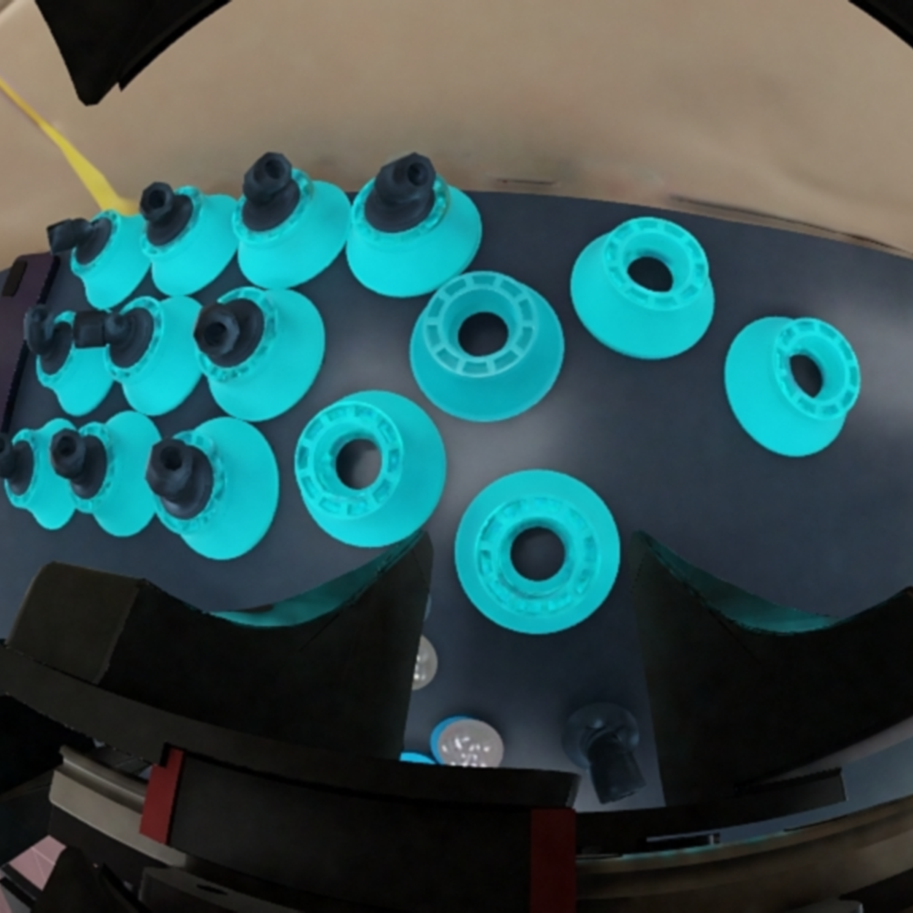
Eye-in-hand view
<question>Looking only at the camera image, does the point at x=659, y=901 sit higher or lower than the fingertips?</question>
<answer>lower</answer>
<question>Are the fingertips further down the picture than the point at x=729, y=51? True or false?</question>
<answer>true</answer>
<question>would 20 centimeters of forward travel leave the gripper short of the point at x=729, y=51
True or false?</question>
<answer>false</answer>
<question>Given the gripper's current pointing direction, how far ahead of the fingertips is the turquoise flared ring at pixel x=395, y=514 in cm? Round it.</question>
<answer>2</answer>
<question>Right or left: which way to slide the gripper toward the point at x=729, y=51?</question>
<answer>right</answer>
